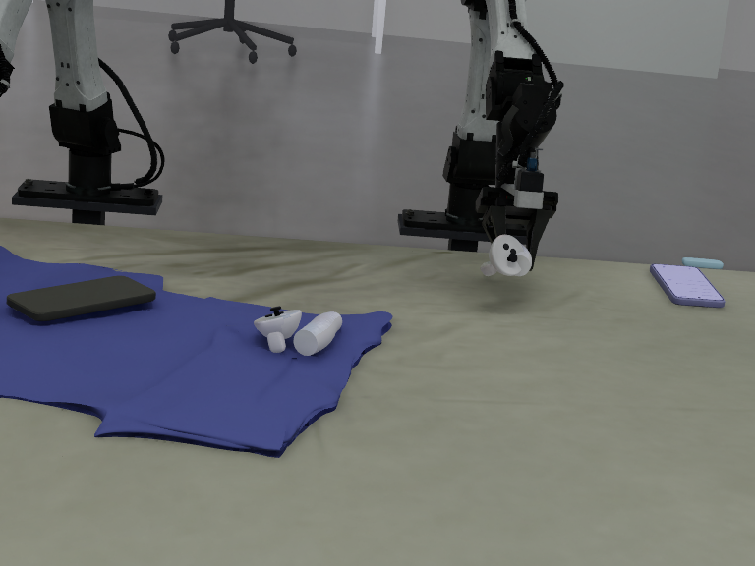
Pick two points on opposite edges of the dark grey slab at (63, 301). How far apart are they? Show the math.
Physical span ≈ 16.0 cm
Opposite edges: (15, 309), (148, 287)
Span in the image = √((148 − 15)² + (309 − 287)²) = 135 px
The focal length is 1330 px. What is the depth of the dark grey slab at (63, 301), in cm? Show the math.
Depth = focal length × physical span ÷ span in the image = 1330 × 16.0 ÷ 135 = 157.6 cm
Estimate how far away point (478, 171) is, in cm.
204.4
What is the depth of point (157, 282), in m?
1.677
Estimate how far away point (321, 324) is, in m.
1.498
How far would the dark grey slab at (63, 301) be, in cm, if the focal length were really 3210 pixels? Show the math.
Depth = focal length × physical span ÷ span in the image = 3210 × 16.0 ÷ 135 = 380.4 cm
